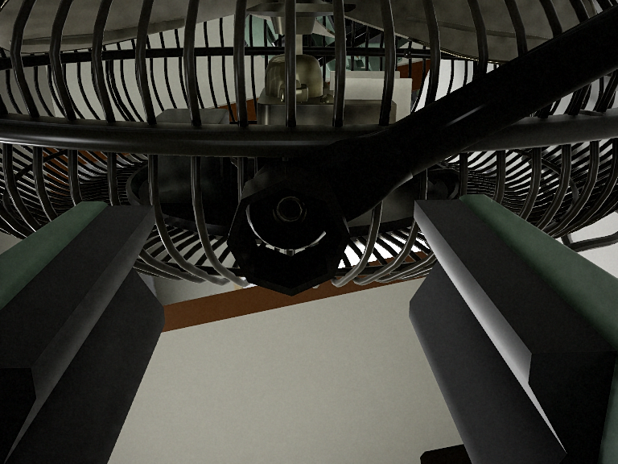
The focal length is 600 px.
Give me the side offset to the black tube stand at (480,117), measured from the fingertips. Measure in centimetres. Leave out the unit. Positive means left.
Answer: -3.7
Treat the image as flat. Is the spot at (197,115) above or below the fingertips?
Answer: above
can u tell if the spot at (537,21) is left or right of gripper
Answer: right
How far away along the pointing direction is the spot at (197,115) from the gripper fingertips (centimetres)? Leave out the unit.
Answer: 2.9
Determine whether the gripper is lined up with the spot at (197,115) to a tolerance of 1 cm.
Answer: no
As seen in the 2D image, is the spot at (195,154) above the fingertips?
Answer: yes
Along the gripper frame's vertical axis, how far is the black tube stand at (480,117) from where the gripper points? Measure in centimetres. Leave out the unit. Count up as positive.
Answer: 2.2
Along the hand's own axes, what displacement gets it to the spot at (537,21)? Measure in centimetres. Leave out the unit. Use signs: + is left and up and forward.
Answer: (-9.6, 4.1, 14.3)
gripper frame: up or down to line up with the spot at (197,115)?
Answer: up
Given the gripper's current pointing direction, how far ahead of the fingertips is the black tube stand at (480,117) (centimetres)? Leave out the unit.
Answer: 1.7
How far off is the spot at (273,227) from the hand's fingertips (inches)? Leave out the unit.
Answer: 0.8
